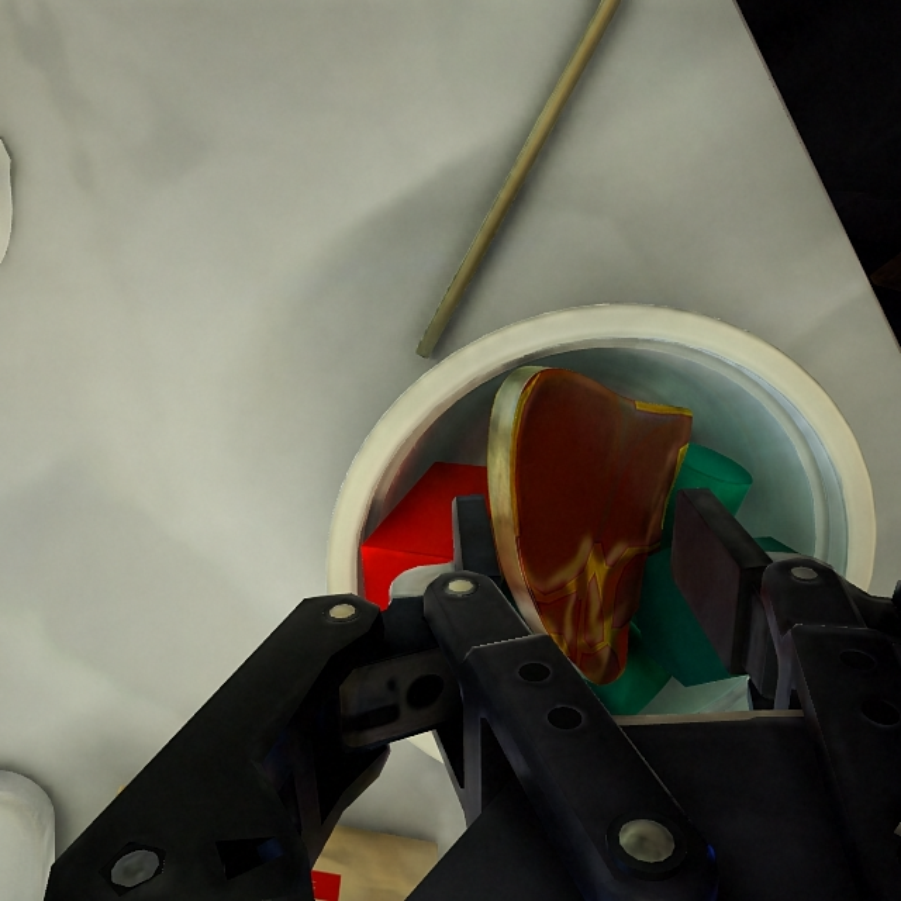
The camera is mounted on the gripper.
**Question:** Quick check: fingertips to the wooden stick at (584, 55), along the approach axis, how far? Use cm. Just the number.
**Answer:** 9.4

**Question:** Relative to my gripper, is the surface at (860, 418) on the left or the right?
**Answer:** right

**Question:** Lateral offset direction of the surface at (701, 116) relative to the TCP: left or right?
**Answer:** right

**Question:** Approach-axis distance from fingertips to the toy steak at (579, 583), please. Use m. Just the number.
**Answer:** 0.041

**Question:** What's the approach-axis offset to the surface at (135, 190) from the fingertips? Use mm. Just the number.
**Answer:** 100

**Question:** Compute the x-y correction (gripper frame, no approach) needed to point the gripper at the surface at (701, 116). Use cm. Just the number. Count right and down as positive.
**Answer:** (+5.2, -8.8)

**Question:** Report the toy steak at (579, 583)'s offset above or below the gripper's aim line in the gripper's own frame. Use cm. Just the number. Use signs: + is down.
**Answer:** +3.8

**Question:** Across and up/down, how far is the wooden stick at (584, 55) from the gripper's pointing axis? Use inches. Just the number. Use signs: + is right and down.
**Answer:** (+0.6, -4.1)

